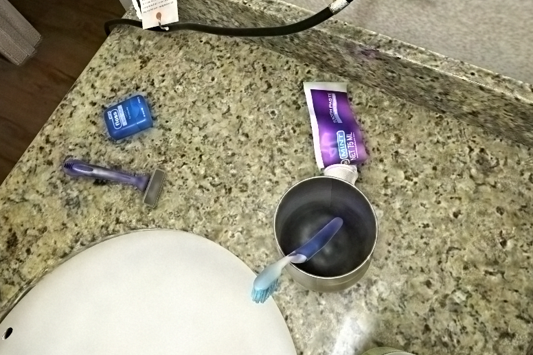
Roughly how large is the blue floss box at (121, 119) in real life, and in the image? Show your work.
Actual span ≈ 5.2 cm
Edges: (106, 126), (148, 109)
Span in the image = √((148 − 106)² + (126 − 109)²) = 45 px
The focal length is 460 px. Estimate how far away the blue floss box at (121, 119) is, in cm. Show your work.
Depth = focal length × actual span ÷ span in the image = 460 × 5.2 ÷ 45 = 53.2 cm
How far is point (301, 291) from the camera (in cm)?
44.0
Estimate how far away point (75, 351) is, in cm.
55.8
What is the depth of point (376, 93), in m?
0.51
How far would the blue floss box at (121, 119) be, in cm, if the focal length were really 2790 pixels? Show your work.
Depth = focal length × actual span ÷ span in the image = 2790 × 5.2 ÷ 45 = 322.4 cm
